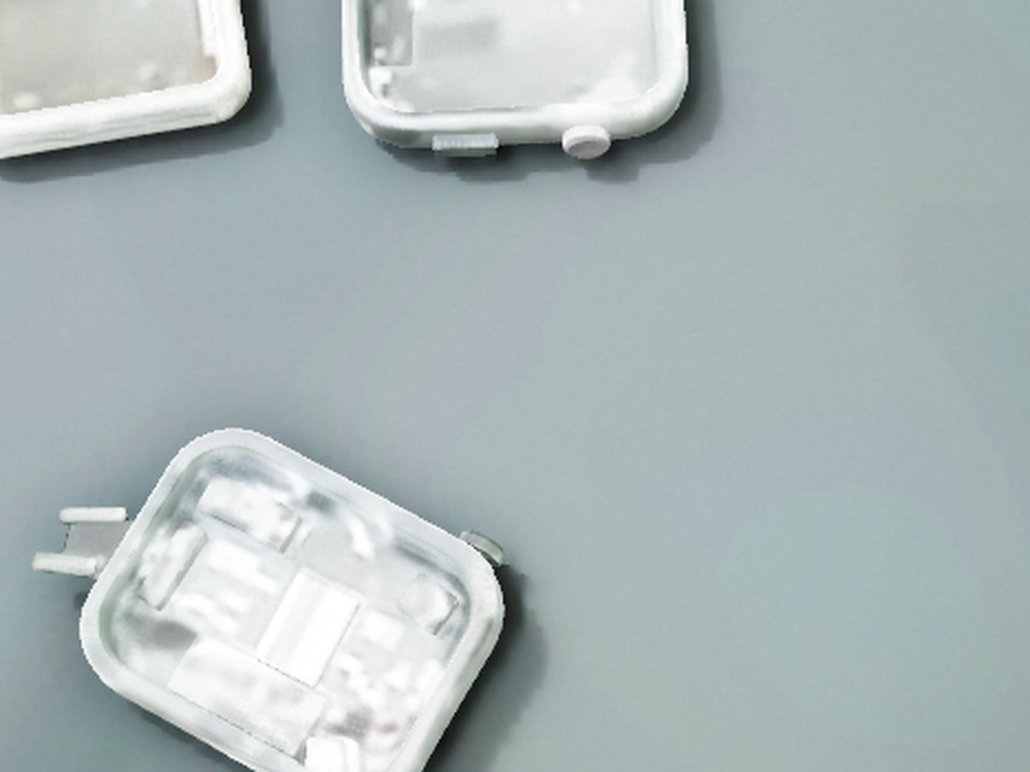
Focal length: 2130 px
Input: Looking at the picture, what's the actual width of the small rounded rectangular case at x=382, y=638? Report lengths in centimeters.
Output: The small rounded rectangular case at x=382, y=638 is approximately 4.9 centimetres in width.
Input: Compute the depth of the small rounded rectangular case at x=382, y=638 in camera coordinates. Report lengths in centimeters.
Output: From the lens, the small rounded rectangular case at x=382, y=638 is about 25.5 centimetres away.
